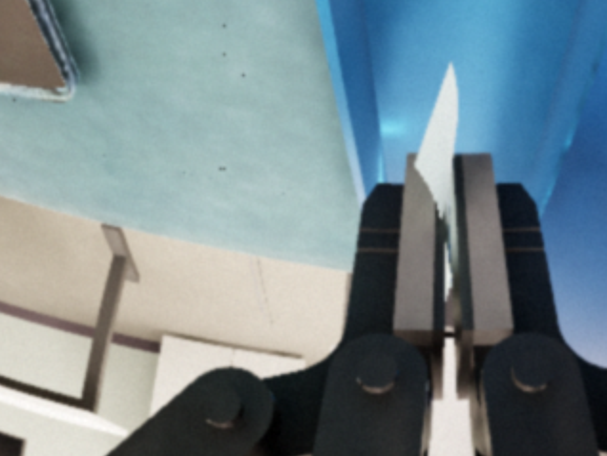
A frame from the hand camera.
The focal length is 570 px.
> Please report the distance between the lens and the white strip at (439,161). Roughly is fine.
8 cm.
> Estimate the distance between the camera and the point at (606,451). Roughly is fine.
6 cm.
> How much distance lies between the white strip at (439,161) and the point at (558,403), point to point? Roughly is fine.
4 cm.
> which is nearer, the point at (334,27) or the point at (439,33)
The point at (334,27).
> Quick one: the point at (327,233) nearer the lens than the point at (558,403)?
Nope.
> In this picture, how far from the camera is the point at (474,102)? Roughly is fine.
15 cm.
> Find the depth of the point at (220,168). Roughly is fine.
21 cm.
